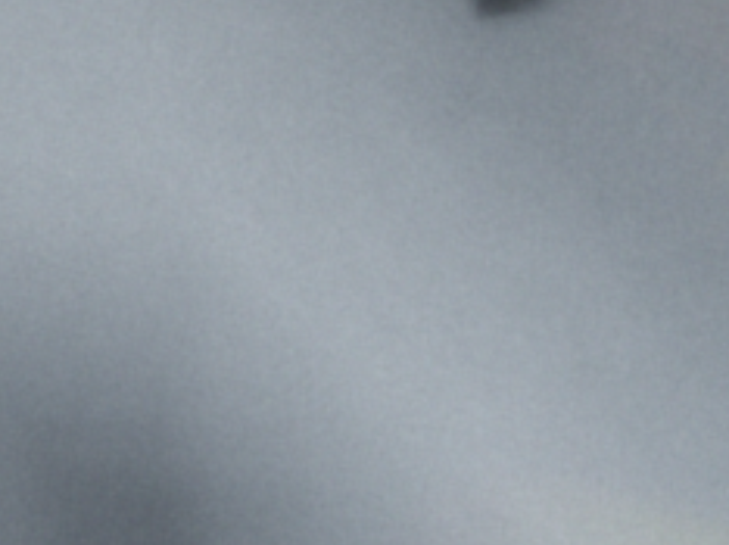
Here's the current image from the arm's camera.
camera to pixel <708, 101> distance pls
In centimetres, please.
Approx. 15.7 centimetres
How far is it from pixel <104, 453> over to pixel <126, 154>? In centimetres, please.
Approx. 3.0 centimetres
How far does the camera sit from pixel <409, 101>? In centimetres, please.
Approx. 15.3 centimetres
Quick sanity check: pixel <104, 453> more than 20 centimetres out from the camera?
No
Would you say pixel <144, 147> lies more than 9.3 centimetres from where the camera is?
Yes
how far away is pixel <475, 350> from the camera in this shot
In centimetres, please.
Approx. 15.8 centimetres
I need to know if pixel <126, 154> is closer than 6.5 centimetres to the camera.
No
How far into the scene is pixel <278, 297>, counting from the camera? In centimetres, please.
Approx. 15.4 centimetres
